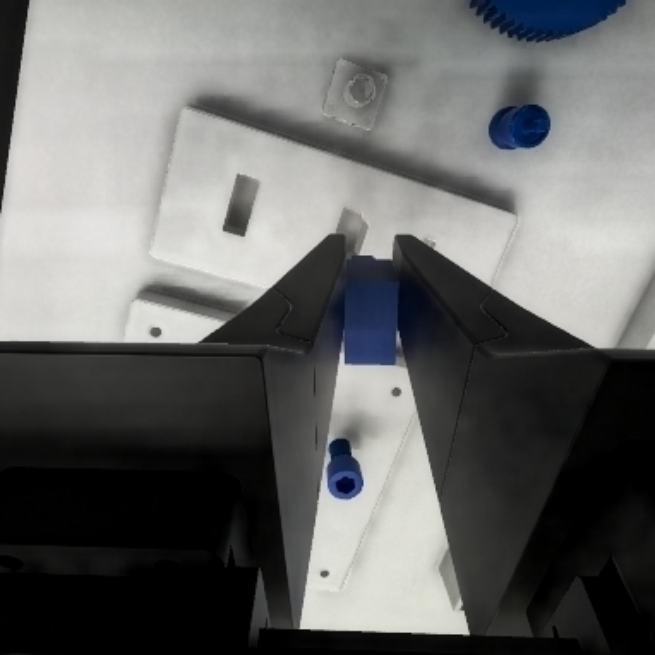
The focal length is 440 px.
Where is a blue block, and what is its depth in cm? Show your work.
Pixel: (374, 343)
Edge pixels: (369, 364), (373, 255)
Span in pixels = sqrt((373 - 369)**2 + (364 - 255)**2) = 109 px
True span ~ 2.7 cm
Depth = focal length * true span / span in pixels = 440 * 2.7 / 109 = 10.9 cm
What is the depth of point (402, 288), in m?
0.093
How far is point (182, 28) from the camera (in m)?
0.134
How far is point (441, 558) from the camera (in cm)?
19.9
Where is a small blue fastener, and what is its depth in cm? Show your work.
Pixel: (336, 472)
Edge pixels: (344, 438), (344, 498)
Span in pixels = 498 - 438 = 60 px
True span ~ 2.1 cm
Depth = focal length * true span / span in pixels = 440 * 2.1 / 60 = 15.4 cm
